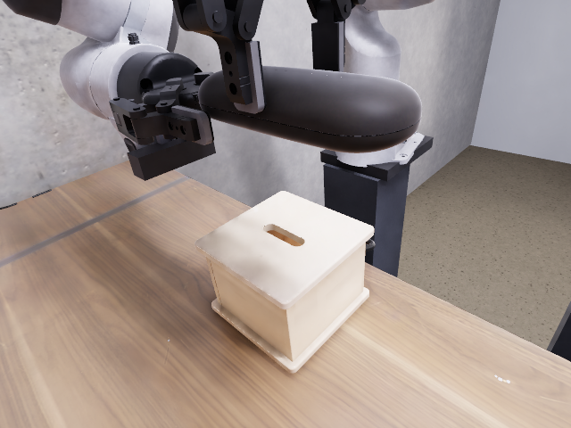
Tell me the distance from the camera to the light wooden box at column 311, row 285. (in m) The depth of the light wooden box at column 311, row 285 is 0.343 m.
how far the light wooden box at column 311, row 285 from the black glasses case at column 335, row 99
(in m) A string stretched from the light wooden box at column 311, row 285 to the black glasses case at column 335, row 99 would measure 0.206 m.
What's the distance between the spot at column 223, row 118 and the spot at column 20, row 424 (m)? Going straight from the spot at column 223, row 118 to the spot at column 20, row 424 covers 0.381 m.
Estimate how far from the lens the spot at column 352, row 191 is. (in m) Looking through the camera, the spot at column 352, row 191 is about 0.781 m away.
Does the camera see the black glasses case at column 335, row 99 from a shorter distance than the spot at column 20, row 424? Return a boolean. True
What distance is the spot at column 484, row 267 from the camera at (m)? The camera is separated from the spot at column 484, row 267 by 1.696 m.
